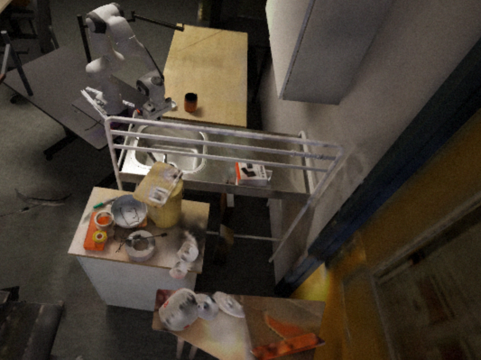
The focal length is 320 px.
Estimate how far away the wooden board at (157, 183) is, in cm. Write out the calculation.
Real size: about 14.9 cm
Opposite edges: (145, 176), (171, 192)
Size in pixels = sqrt((171 - 145)^2 + (192 - 176)^2) = 31 px
Distance = focal length * real size / size in pixels = 320 * 14.9 / 31 = 153.8 cm
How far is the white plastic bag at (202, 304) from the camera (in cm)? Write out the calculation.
Real size: about 33.5 cm
Opposite edges: (158, 313), (232, 298)
Size in pixels = sqrt((232 - 158)^2 + (313 - 298)^2) = 76 px
Distance = focal length * real size / size in pixels = 320 * 33.5 / 76 = 141.1 cm
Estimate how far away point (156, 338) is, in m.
2.174
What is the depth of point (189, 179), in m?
1.866
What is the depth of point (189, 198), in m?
2.868
